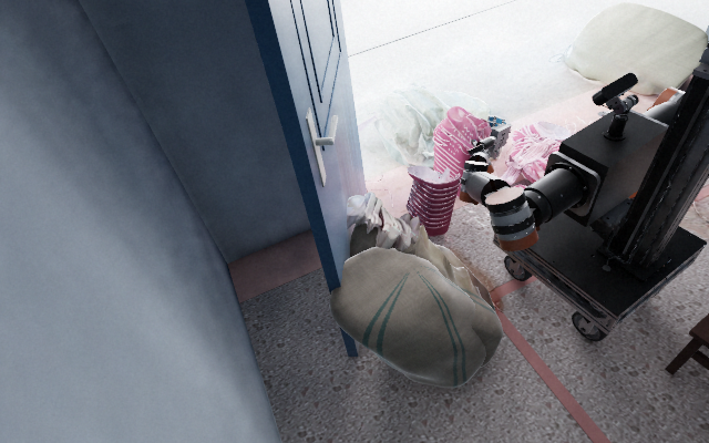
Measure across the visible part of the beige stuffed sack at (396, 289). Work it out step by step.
Actual size ≈ 69.9 cm
Edge pixels: (350, 241), (476, 373)
Apparent size = √((476 − 350)² + (373 − 241)²) = 182 px
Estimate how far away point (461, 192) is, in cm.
165.2
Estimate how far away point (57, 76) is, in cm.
83.8
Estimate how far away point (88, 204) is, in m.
0.723
